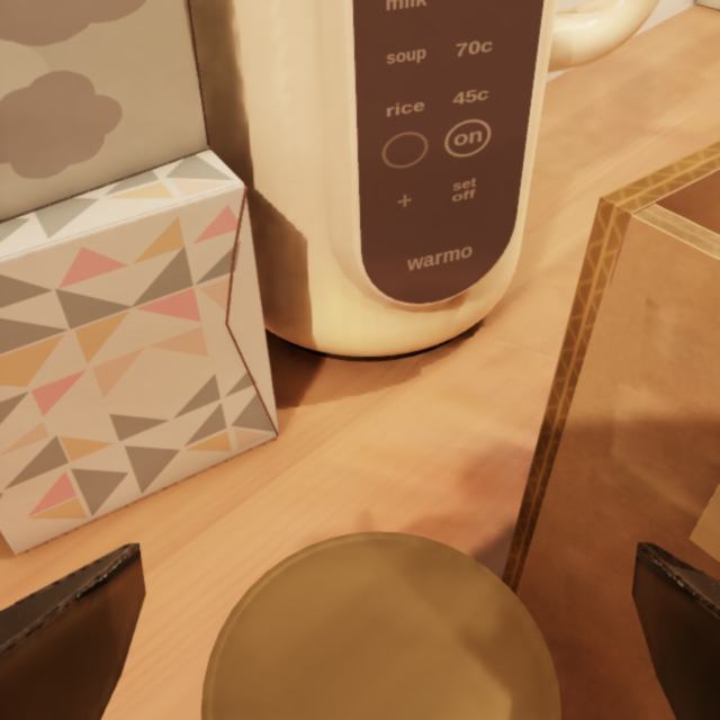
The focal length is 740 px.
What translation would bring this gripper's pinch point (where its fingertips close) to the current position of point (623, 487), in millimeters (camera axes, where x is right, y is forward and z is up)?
(48, 18, 12)

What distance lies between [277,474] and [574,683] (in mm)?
143

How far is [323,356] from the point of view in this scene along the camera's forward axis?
351 mm

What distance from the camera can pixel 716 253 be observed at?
0.111m

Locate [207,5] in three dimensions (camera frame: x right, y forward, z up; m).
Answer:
(-0.051, 0.250, 0.120)

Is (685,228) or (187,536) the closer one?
(685,228)

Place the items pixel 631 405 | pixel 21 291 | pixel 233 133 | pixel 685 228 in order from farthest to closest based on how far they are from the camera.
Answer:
pixel 233 133 > pixel 21 291 > pixel 631 405 > pixel 685 228

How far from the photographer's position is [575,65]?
33.9 cm

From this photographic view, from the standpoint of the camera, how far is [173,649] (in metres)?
0.249

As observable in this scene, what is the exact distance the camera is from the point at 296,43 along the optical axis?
24.0 cm

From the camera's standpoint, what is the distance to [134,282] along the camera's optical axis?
23.2cm

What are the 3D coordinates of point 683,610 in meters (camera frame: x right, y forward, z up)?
(0.048, 0.109, -0.037)

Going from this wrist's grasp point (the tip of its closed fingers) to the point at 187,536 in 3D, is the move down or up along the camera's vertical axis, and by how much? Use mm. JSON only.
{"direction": "down", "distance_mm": 29}

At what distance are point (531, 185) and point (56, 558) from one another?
1.122 feet

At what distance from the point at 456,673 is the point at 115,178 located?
0.177m

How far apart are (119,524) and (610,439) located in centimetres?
20.4

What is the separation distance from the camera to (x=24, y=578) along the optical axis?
0.269 meters

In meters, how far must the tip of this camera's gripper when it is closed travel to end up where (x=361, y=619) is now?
0.026

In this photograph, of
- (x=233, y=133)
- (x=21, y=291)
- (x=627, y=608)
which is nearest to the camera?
(x=627, y=608)

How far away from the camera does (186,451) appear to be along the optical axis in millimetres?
290

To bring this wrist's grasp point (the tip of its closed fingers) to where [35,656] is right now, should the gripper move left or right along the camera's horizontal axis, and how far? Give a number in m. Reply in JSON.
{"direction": "left", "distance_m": 0.048}

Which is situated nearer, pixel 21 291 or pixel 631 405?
pixel 631 405

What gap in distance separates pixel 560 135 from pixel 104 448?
1.257 feet

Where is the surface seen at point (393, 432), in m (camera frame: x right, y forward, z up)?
(0.014, 0.317, -0.031)

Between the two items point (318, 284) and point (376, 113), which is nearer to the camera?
point (376, 113)

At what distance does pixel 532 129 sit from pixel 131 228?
167 millimetres

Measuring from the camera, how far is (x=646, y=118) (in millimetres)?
526
